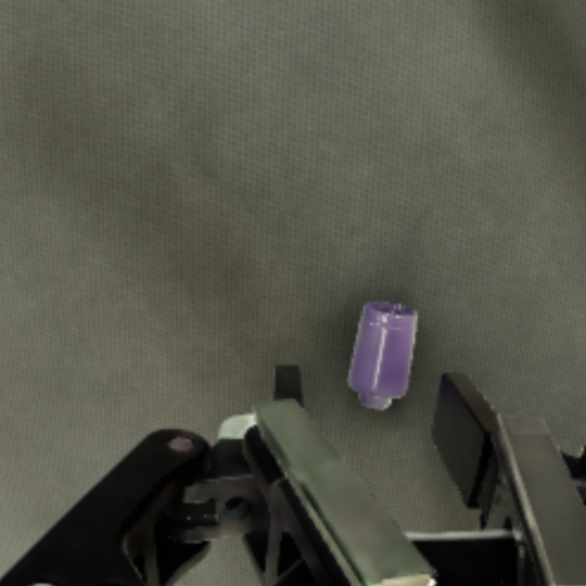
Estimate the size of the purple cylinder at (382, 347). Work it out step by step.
Physical size ~ 3.1 cm
Edge pixels: (373, 407), (390, 304)
Apparent size = sqrt((390 - 373)**2 + (407 - 304)**2) = 104 px
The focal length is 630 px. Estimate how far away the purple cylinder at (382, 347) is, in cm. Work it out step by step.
Depth = focal length * physical size / apparent size = 630 * 3.1 / 104 = 18.8 cm
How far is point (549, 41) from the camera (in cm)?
15.6
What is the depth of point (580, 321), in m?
0.185
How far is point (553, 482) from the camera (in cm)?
9.5
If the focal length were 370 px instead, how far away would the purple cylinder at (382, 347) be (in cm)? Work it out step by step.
Depth = focal length * physical size / apparent size = 370 * 3.1 / 104 = 11.0 cm
